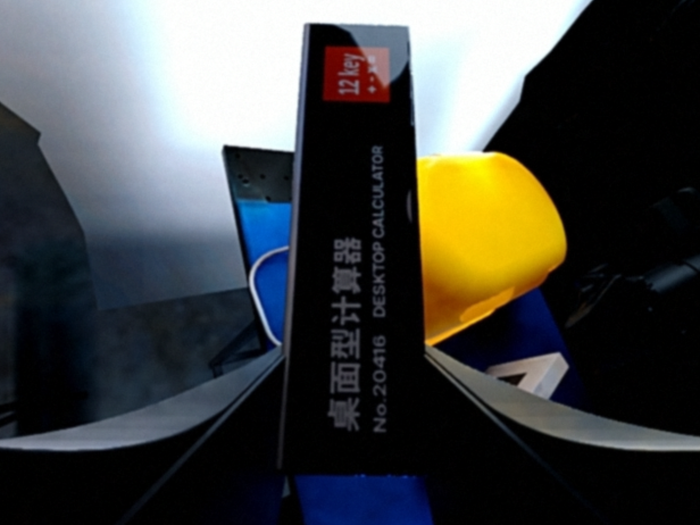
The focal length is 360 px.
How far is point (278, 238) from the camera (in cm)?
39.9
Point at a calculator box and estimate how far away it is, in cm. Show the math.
Pixel: (334, 223)
Endpoints: (353, 475), (361, 23)
Span in pixels = √((361 − 353)² + (475 − 23)²) = 452 px
True span ≈ 13.3 cm
Depth = focal length × true span ÷ span in pixels = 360 × 13.3 ÷ 452 = 10.6 cm
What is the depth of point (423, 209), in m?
0.325
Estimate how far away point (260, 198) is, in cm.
41.0
